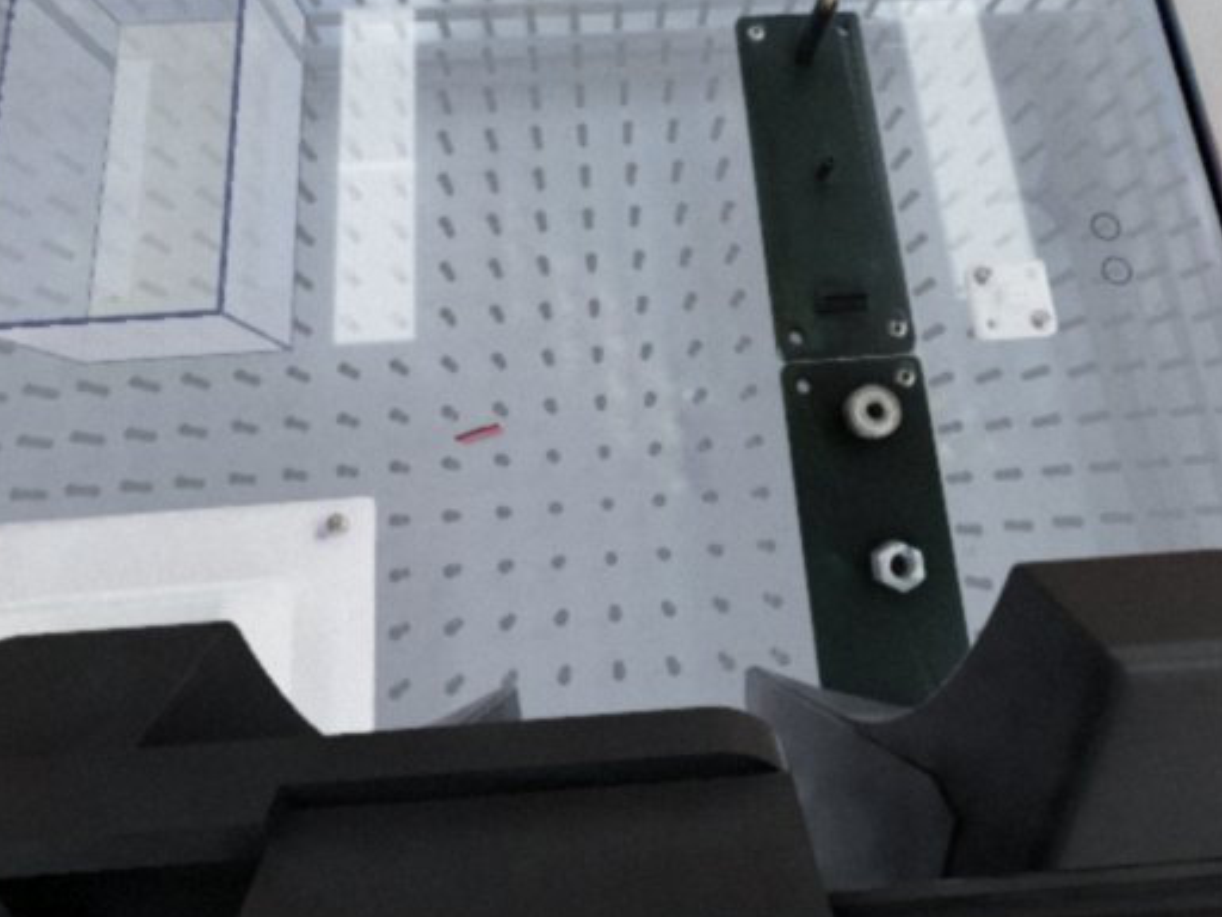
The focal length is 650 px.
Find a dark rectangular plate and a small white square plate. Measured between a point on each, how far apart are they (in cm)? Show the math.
Dark rectangular plate: at (807, 239), depth ≈ 33.4 cm
Small white square plate: at (986, 292), depth ≈ 32.9 cm
Difference across the image ≈ 9.4 cm
Depth difference = 33.4 - 32.9 = 0.5 cm
Straight-line distance = √(difference across the image² + depth difference²) = √(9.4² + 0.5²) = 9.4 cm
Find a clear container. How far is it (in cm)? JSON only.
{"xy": [134, 230], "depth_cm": 32.9}
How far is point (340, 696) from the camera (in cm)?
28.3
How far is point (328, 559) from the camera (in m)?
0.295
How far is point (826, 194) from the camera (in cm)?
34.0
